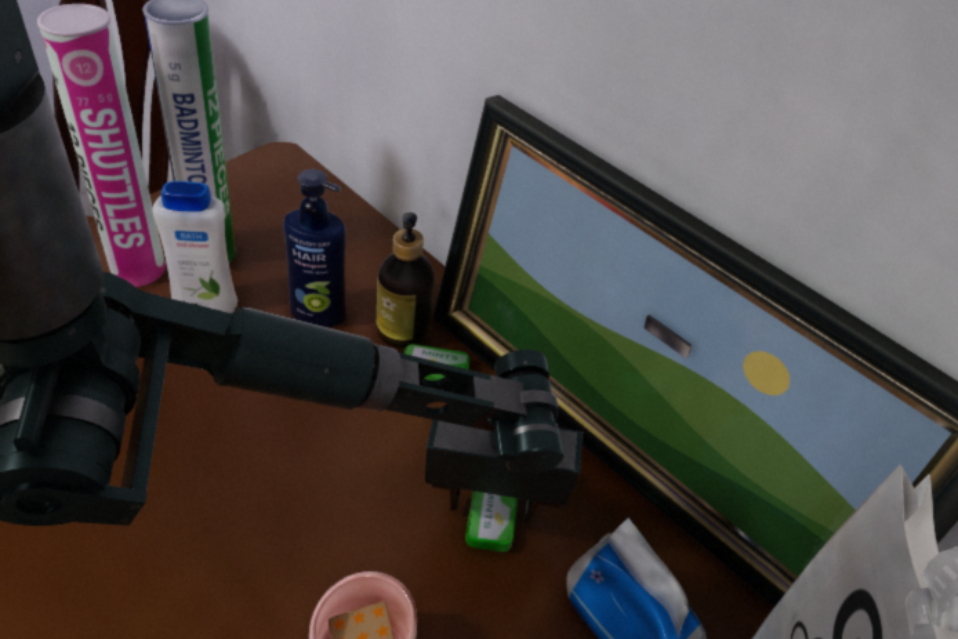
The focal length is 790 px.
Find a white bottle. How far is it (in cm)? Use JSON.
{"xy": [178, 228], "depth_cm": 96.8}
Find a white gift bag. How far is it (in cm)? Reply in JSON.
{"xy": [900, 609], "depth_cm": 55.2}
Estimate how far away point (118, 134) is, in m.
0.942
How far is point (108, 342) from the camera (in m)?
0.442
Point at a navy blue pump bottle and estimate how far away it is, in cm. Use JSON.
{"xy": [314, 229], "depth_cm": 97.7}
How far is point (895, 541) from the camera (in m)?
0.575
